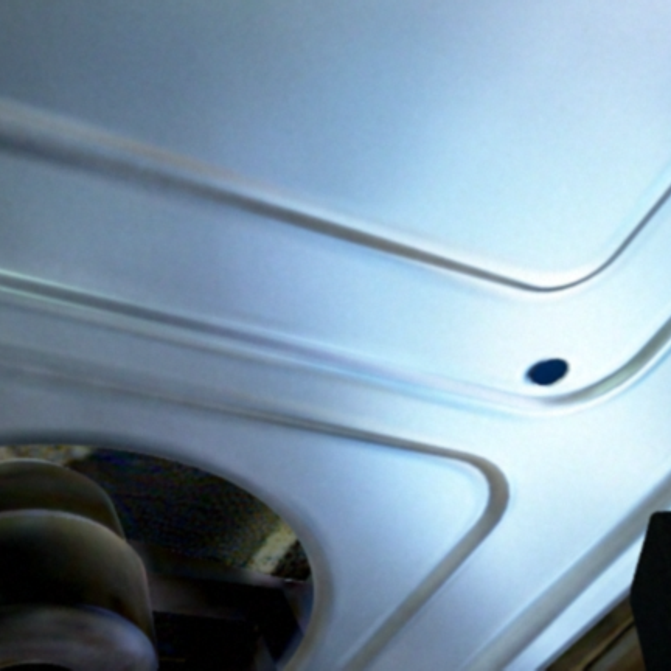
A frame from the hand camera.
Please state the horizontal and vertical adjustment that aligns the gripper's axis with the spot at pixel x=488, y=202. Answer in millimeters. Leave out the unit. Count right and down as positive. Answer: 41, -12
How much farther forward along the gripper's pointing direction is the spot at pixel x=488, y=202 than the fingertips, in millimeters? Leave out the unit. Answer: 79
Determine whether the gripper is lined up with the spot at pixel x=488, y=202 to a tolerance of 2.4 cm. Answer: no
